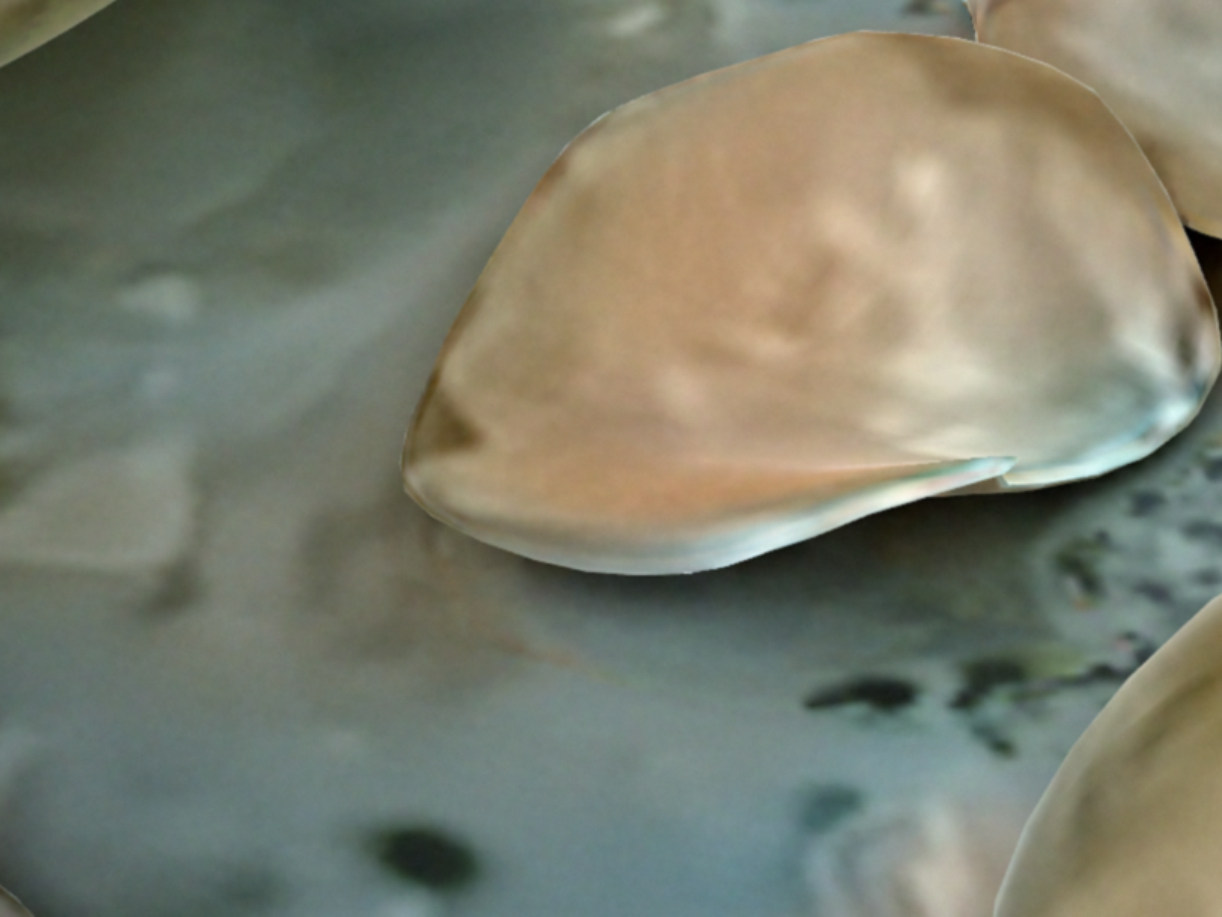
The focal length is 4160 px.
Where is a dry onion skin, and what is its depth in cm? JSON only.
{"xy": [694, 283], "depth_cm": 42.1}
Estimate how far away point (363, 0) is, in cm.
46.5
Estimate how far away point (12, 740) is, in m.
0.378
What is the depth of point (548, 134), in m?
0.447
